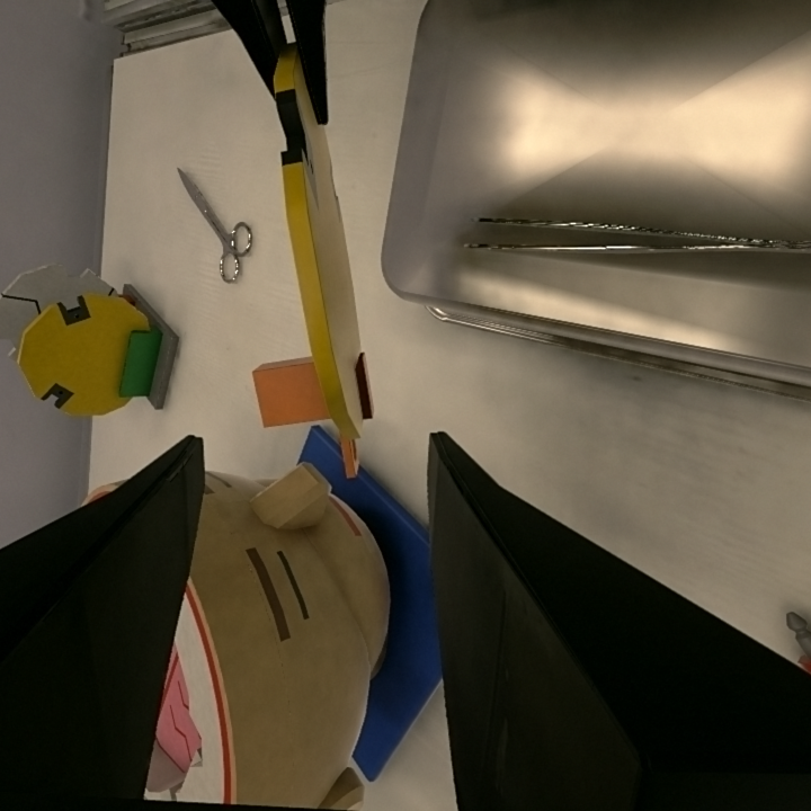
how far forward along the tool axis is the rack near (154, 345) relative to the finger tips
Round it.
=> 41 cm.
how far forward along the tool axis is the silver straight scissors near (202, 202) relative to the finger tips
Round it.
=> 39 cm.
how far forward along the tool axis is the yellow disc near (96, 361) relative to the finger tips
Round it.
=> 38 cm.
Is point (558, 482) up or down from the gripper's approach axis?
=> Down.
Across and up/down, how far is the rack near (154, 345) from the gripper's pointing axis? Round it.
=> Left by 17 cm, down by 4 cm.
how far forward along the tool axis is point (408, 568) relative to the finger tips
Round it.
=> 17 cm.
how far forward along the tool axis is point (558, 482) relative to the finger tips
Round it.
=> 13 cm.
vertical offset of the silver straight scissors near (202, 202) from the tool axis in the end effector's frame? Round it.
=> Up by 9 cm.
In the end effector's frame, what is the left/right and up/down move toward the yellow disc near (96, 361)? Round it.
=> Left by 22 cm, down by 5 cm.
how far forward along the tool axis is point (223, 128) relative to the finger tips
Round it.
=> 38 cm.
